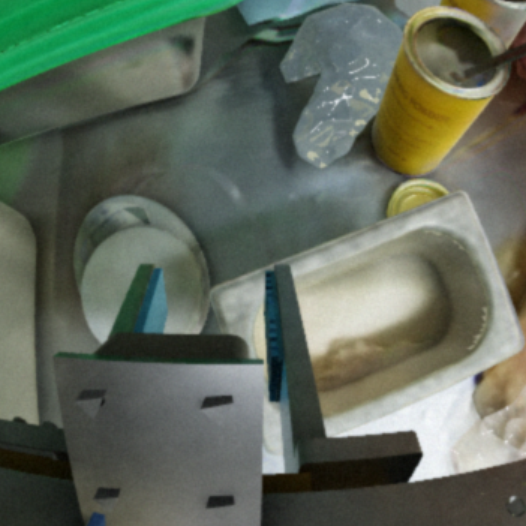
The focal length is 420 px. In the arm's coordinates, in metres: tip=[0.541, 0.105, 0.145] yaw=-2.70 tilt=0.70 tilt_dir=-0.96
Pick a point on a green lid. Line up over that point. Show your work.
Green lid: at (56, 0)
Where the gripper would land: (247, 302)
Gap right in the picture ≈ -0.136 m
Gap up in the picture ≈ 0.217 m
Picture right, in the arm's axes = (cos(yaw), sin(yaw)) = (cos(-2.70), sin(-2.70)) = (-0.904, -0.427)
Picture up, in the arm's axes = (-sin(yaw), cos(yaw)) = (0.427, -0.904)
Move = gap right × picture right + gap up × picture up = -0.136 × (-0.904, -0.427) + 0.217 × (0.427, -0.904) = (0.216, -0.138) m
New position = tip + move = (0.541, 0.105) + (0.216, -0.138) = (0.757, -0.033) m
Length of the move = √(0.216² + (-0.138)²) = 0.256 m
Lined up before the move (within 0.02 m)? 0.256 ≥ 0.02, so no
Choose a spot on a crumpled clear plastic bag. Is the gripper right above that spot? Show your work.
Crumpled clear plastic bag: at (343, 41)
Where the gripper would land: (247, 302)
Gap right in the picture ≈ 0.074 m
Gap up in the picture ≈ 0.198 m
Picture right, in the arm's axes = (cos(yaw), sin(yaw)) = (cos(-2.70), sin(-2.70)) = (-0.904, -0.427)
Picture up, in the arm's axes = (-sin(yaw), cos(yaw)) = (0.427, -0.904)
Move = gap right × picture right + gap up × picture up = 0.074 × (-0.904, -0.427) + 0.198 × (0.427, -0.904) = (0.018, -0.211) m
New position = tip + move = (0.541, 0.105) + (0.018, -0.211) = (0.559, -0.106) m
Length of the move = √(0.018² + (-0.211)²) = 0.212 m
Lined up (within 0.02 m)? 0.212 ≥ 0.02, so no
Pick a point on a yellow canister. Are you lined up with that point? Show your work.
Yellow canister: at (457, 38)
Where the gripper would land: (247, 302)
Gap right in the picture ≈ 0.153 m
Gap up in the picture ≈ 0.176 m
Picture right, in the arm's axes = (cos(yaw), sin(yaw)) = (cos(-2.70), sin(-2.70)) = (-0.904, -0.427)
Picture up, in the arm's axes = (-sin(yaw), cos(yaw)) = (0.427, -0.904)
Move = gap right × picture right + gap up × picture up = 0.153 × (-0.904, -0.427) + 0.176 × (0.427, -0.904) = (-0.063, -0.224) m
New position = tip + move = (0.541, 0.105) + (-0.063, -0.224) = (0.478, -0.119) m
Length of the move = √((-0.063)² + (-0.224)²) = 0.233 m
Lined up (within 0.02 m)? 0.233 ≥ 0.02, so no
